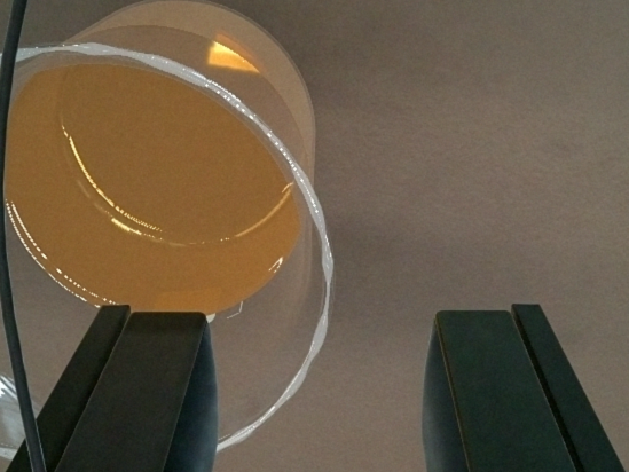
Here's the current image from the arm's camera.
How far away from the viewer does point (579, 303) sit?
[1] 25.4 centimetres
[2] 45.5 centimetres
[1]
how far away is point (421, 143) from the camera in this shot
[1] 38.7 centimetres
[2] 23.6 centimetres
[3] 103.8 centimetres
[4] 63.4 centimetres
[2]
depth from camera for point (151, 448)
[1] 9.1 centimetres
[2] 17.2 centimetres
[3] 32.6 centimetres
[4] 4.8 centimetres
[1]
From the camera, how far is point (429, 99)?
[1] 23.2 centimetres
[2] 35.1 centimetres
[1]
